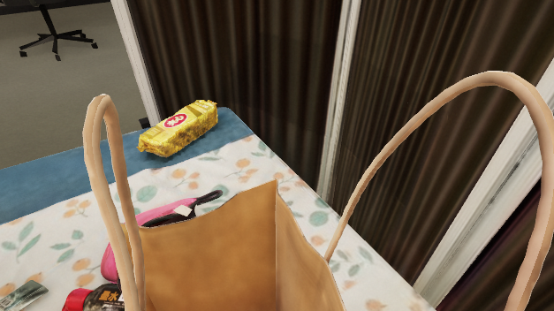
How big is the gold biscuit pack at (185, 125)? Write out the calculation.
True span ≈ 17.1 cm
Edge pixels: (146, 150), (216, 107)
Apparent span = √((216 − 146)² + (150 − 107)²) = 82 px
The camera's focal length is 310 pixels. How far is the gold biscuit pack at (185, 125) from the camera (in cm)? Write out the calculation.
Depth = focal length × true span / apparent span = 310 × 17.1 / 82 = 64.6 cm
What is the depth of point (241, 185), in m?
0.570
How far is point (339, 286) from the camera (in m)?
0.425
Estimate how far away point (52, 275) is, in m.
0.433
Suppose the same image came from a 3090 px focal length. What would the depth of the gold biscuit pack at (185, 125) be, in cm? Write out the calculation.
Depth = focal length × true span / apparent span = 3090 × 17.1 / 82 = 644.4 cm
